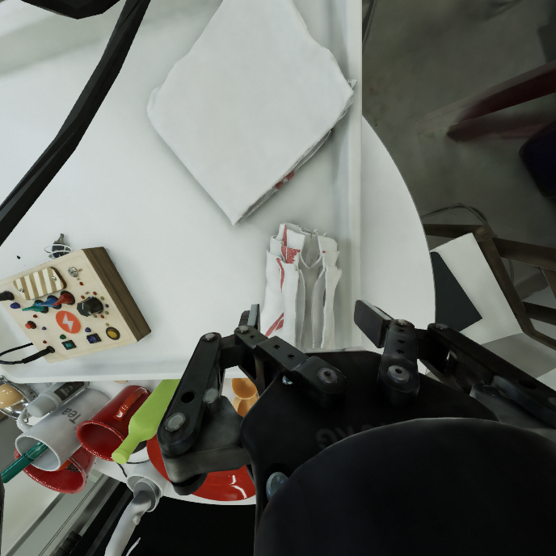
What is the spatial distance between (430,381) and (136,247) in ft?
1.118

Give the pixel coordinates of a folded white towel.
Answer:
(230, 77)

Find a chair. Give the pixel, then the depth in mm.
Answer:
(511, 318), 606 mm

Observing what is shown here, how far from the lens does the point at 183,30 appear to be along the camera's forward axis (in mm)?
205

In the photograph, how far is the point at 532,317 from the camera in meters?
0.573

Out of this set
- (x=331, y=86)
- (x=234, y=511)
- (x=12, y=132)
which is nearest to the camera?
(x=331, y=86)

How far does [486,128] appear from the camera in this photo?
80.6 centimetres

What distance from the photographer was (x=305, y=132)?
19.8 cm

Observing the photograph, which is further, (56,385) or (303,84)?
(56,385)

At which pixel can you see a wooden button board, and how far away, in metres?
(90, 311), 0.248 metres

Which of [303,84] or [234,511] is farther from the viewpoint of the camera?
[234,511]

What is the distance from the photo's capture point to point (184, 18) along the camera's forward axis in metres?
0.203

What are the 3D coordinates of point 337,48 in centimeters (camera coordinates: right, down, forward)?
(5.3, -20.9, 19.0)

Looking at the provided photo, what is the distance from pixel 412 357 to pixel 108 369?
0.449 meters

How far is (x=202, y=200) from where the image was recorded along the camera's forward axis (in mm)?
244

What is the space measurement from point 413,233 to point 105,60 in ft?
0.925

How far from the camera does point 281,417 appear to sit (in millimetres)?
59

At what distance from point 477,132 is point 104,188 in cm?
124.3

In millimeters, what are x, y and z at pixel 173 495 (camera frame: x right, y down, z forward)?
(-270, 563, 432)

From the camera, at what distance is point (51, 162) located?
0.204 ft
